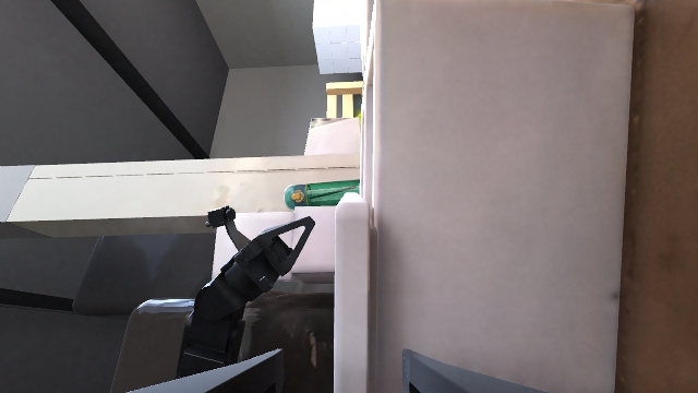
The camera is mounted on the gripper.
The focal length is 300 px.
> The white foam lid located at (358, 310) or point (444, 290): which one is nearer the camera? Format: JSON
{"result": "white foam lid located at (358, 310)"}
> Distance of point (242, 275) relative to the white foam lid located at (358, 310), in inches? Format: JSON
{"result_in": 12}
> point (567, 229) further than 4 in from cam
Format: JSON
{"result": true}
